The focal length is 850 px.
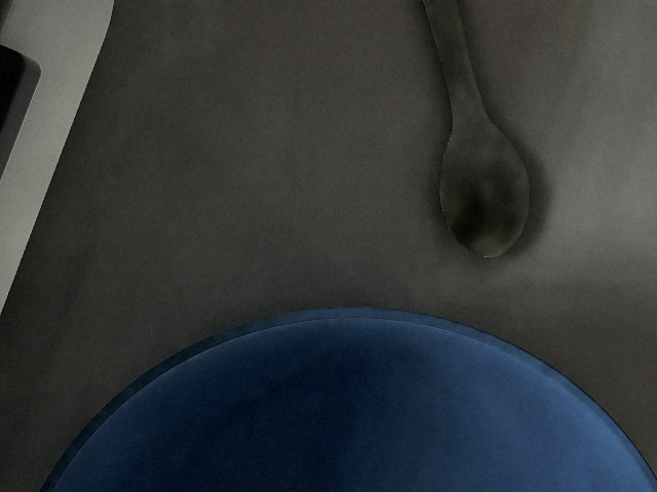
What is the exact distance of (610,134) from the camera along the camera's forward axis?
0.268 meters

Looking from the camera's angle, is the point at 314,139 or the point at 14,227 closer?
the point at 14,227

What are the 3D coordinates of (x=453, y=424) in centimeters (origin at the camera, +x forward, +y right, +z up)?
(25.8, 3.8, -5.5)

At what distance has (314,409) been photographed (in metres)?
0.260

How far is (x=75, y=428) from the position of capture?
27.2 centimetres

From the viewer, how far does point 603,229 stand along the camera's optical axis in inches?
10.59

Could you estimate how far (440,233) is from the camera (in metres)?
0.269

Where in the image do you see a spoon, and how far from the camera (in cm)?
[479, 149], 26.4 cm

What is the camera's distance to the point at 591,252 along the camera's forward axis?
26.9cm

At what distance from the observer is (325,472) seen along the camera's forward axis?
261 millimetres

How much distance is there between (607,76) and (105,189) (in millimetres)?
162

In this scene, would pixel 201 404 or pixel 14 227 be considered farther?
pixel 201 404

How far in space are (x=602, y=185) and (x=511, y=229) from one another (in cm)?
3.4

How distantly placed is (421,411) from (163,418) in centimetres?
7.7

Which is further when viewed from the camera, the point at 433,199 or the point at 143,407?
the point at 433,199

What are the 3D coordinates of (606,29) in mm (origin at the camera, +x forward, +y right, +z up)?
(266, 87, 68)

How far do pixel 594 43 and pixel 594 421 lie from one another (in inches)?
4.93

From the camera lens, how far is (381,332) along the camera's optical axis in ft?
0.768
